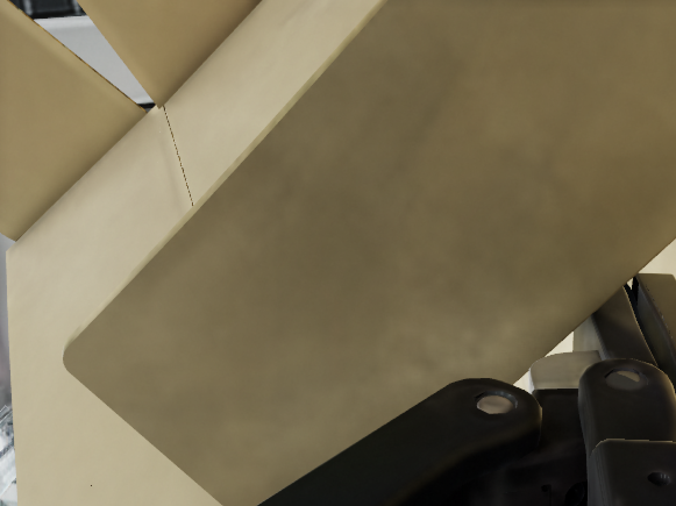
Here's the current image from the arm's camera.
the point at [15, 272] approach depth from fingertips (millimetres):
112
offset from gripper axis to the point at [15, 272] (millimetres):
162 to the left, 35 down
